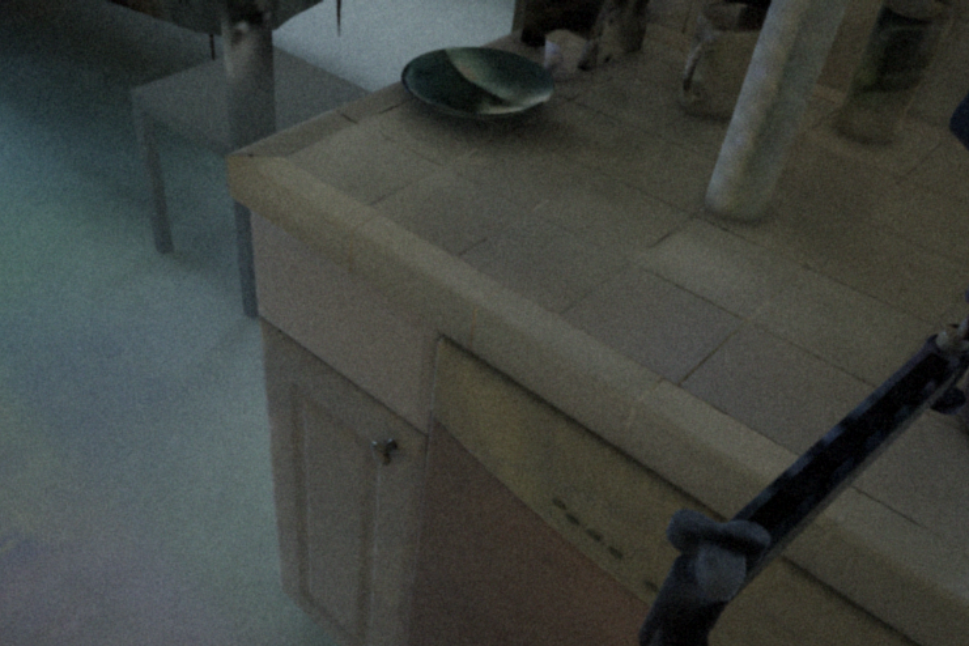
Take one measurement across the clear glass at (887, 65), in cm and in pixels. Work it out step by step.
Actual size ≈ 6.9 cm
Opposite edges: (861, 52), (921, 82)
Apparent size = √((921 − 861)² + (82 − 52)²) = 67 px
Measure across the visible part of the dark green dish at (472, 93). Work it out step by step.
Actual size ≈ 17.7 cm
Opposite edges: (401, 83), (554, 83)
Apparent size = 554 − 401 = 153 px
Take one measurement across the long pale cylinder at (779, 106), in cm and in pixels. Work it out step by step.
Actual size ≈ 5.7 cm
Opposite edges: (741, 91), (802, 115)
Apparent size = √((802 − 741)² + (115 − 91)²) = 66 px
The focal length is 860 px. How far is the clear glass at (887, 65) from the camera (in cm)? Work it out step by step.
Distance from the camera = focal length × actual size ÷ apparent size = 860 × 6.9 ÷ 67 = 88.6 cm
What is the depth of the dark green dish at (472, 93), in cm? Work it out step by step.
Distance from the camera = focal length × actual size ÷ apparent size = 860 × 17.7 ÷ 153 = 99.5 cm
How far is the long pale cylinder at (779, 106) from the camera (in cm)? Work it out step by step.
Distance from the camera = focal length × actual size ÷ apparent size = 860 × 5.7 ÷ 66 = 74.3 cm
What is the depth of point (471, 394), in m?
0.786
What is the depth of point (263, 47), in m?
1.716
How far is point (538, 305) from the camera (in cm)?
73.8
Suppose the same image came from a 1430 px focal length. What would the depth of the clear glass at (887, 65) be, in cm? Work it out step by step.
Distance from the camera = focal length × actual size ÷ apparent size = 1430 × 6.9 ÷ 67 = 147.3 cm
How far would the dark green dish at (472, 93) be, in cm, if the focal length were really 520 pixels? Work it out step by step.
Distance from the camera = focal length × actual size ÷ apparent size = 520 × 17.7 ÷ 153 = 60.2 cm
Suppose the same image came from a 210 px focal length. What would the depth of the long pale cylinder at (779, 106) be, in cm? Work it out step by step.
Distance from the camera = focal length × actual size ÷ apparent size = 210 × 5.7 ÷ 66 = 18.1 cm
